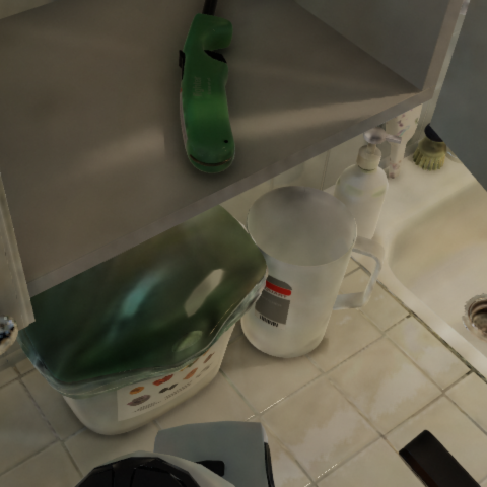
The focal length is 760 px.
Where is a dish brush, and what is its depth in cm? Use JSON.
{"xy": [430, 152], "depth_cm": 126.1}
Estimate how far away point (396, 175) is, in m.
1.26
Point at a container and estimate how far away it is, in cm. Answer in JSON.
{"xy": [116, 378], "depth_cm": 79.6}
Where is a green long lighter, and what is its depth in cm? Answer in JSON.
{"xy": [208, 91], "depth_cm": 57.4}
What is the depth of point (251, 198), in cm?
111.8
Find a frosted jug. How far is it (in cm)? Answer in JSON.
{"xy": [291, 218], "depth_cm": 99.9}
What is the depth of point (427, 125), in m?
1.25
